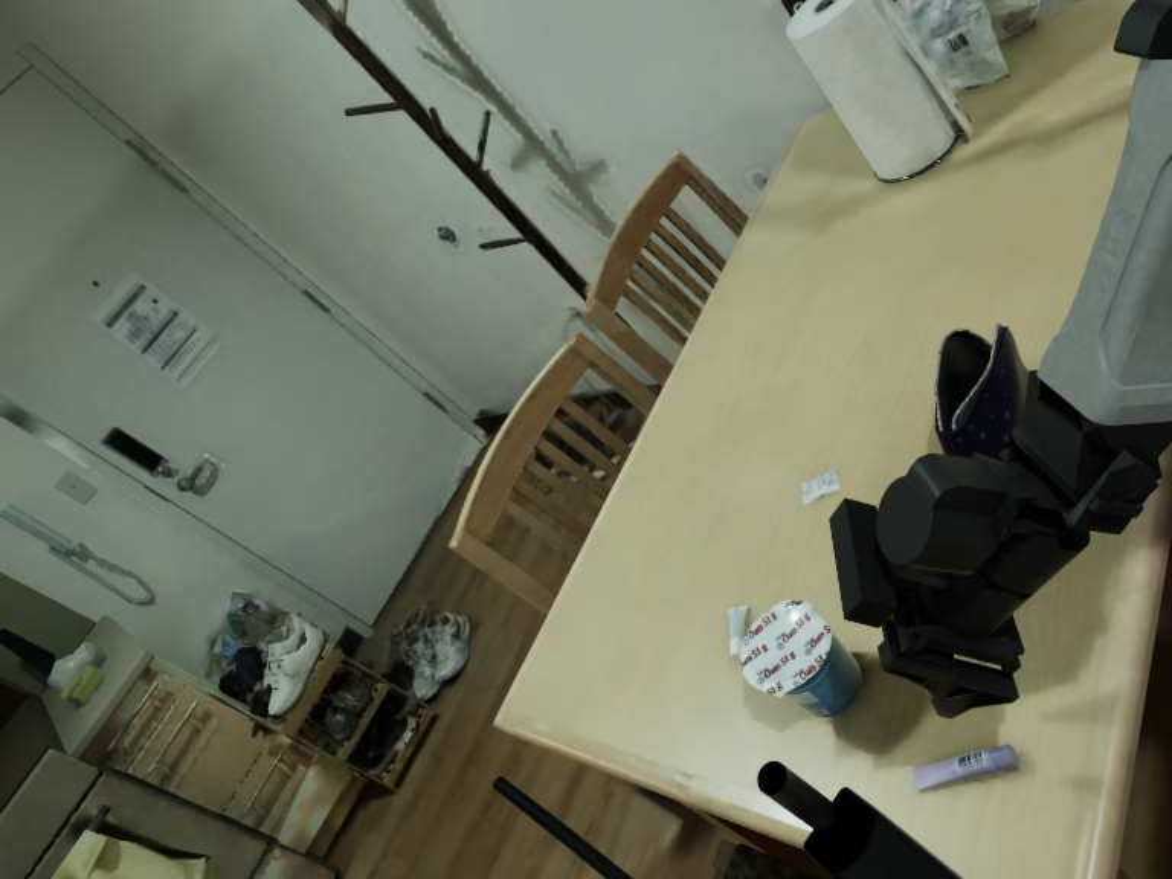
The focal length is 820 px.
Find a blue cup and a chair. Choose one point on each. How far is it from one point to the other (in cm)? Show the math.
Blue cup: at (786, 641), depth ~ 79.2 cm
Chair: at (655, 194), depth ~ 172.3 cm
Offset in the image plane ~ 71.2 cm
Depth offset = 172.3 - 79.2 = 93.1 cm
Distance = sqrt(offset in the image plane**2 + depth offset**2) = sqrt(71.2**2 + 93.1**2) = 117.2 cm
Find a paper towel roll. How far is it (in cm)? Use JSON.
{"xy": [904, 84], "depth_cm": 118.7}
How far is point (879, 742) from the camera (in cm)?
75.2
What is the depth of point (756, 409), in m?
1.183
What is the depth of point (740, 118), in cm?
174.4
